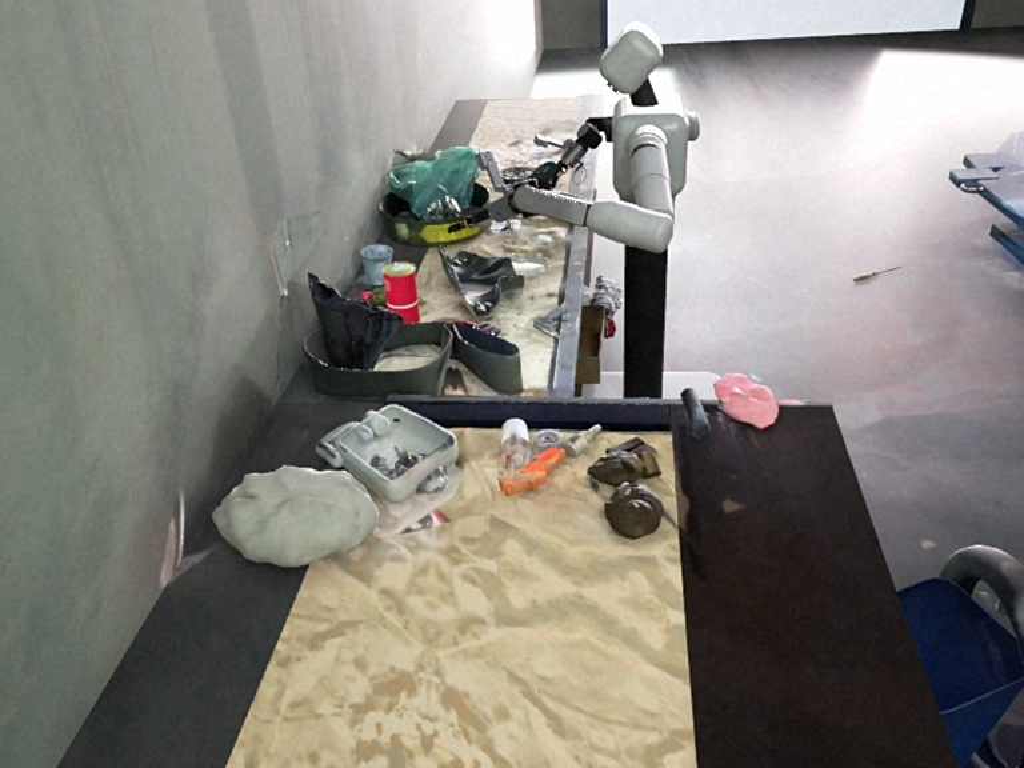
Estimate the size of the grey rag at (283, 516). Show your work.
Real span ≈ 28.2 cm
Edges: (218, 529), (371, 500)
Span in the image = √((371 - 218)² + (529 - 500)²) = 156 px
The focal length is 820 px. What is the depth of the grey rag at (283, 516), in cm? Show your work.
Depth = focal length · real span / span in the image = 820 · 28.2 / 156 = 148.2 cm
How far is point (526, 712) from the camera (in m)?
1.24
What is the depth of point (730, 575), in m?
1.43
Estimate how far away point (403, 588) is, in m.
1.46
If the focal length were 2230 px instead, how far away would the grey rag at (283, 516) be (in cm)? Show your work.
Depth = focal length · real span / span in the image = 2230 · 28.2 / 156 = 403.1 cm
